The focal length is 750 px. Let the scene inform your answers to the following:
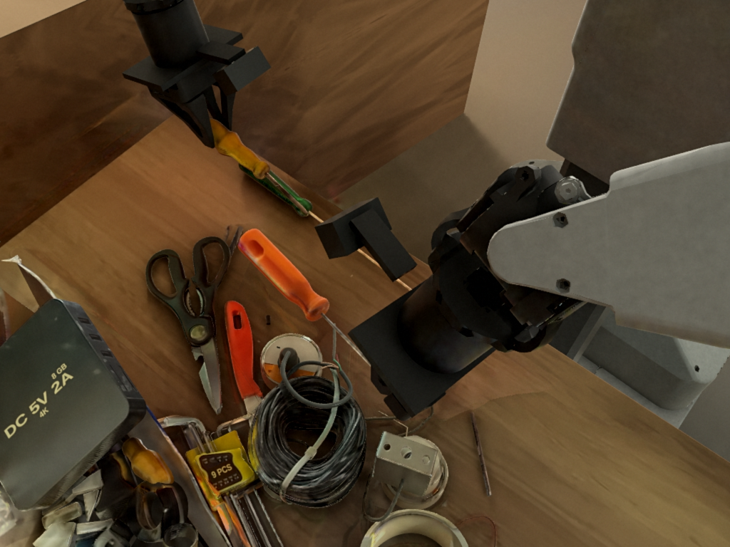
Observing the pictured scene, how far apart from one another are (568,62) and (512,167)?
6.083ft

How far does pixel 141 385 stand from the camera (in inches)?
26.86

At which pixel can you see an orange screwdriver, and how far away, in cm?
(247, 246), 60.2 cm

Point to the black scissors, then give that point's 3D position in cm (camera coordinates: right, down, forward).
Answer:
(209, 374), at (-14.0, 9.1, 67.5)

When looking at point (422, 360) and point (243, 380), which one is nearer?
point (422, 360)

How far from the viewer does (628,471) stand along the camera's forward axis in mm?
663

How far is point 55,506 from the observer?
56.9 cm

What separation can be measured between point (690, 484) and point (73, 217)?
2.130 feet

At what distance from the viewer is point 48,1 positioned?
96.7 centimetres

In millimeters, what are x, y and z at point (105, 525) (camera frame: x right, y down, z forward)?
(-193, 188, 561)

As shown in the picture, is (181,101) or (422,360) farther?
(181,101)

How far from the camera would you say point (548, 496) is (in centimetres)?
64.7

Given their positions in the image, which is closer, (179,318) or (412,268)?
(412,268)

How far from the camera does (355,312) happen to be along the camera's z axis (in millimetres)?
737

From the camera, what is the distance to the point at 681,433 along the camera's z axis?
0.69m

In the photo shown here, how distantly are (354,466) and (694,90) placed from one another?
43.2 cm

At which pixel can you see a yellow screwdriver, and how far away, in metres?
(231, 140), 0.771 metres

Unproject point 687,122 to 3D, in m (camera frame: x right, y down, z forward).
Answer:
(0.289, -0.136, 0.674)

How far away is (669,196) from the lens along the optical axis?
1.041 feet

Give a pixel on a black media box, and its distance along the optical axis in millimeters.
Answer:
(50, 394), 554 millimeters

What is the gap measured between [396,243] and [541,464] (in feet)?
0.95

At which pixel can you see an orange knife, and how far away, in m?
(243, 362), 0.687 m
